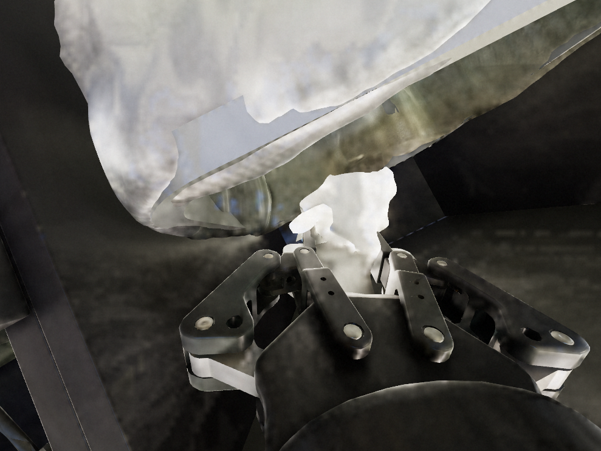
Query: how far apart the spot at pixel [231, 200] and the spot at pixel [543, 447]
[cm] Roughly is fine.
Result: About 29 centimetres apart.
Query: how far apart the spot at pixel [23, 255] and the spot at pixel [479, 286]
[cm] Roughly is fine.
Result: About 22 centimetres apart.
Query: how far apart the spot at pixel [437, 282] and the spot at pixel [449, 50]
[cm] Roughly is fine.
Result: About 11 centimetres apart.
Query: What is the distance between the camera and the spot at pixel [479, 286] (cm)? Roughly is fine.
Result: Around 11 centimetres.
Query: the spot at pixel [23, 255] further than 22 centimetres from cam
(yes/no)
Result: No
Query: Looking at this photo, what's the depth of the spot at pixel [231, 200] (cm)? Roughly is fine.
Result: Depth: 29 centimetres.
